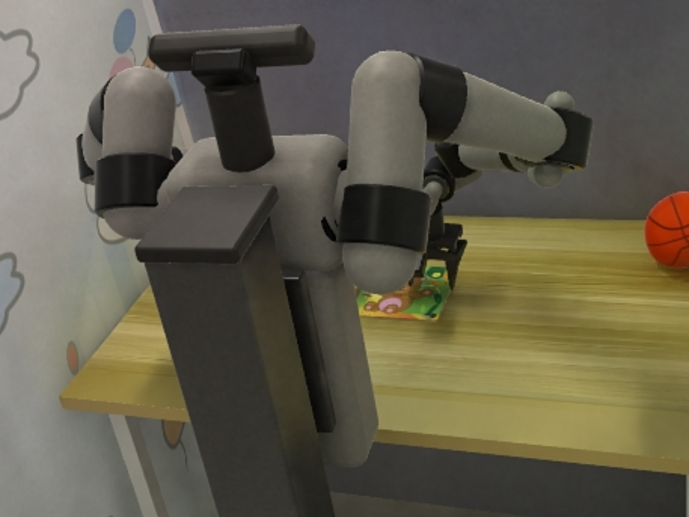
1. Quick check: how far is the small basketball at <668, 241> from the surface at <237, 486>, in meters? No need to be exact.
0.8
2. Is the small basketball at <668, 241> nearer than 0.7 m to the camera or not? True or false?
False.
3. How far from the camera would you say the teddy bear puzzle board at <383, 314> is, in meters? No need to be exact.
1.7
